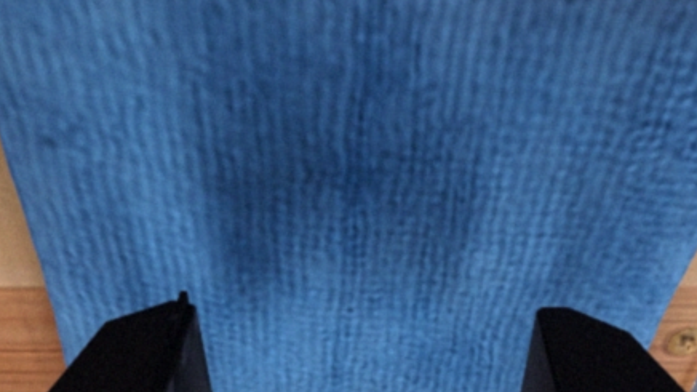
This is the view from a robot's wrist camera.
Query: What's the depth to pixel x=517, y=5 in millimetres?
Result: 79 mm.
Query: Less than 60 mm from the camera: is that where pixel x=119, y=32 is?
Result: No.
Query: I want to know how far pixel x=218, y=116 is from the camera. Give it in millimetres.
Result: 88 mm.
